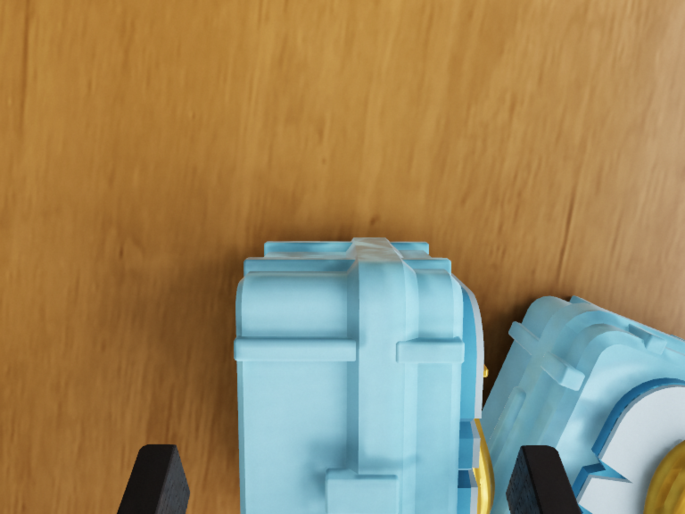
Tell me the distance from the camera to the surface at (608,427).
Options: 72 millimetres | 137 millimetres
137 millimetres
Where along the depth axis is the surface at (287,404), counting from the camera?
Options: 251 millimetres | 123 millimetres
123 millimetres
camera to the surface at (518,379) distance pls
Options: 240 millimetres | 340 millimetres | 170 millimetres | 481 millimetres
170 millimetres
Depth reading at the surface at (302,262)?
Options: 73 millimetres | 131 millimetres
131 millimetres
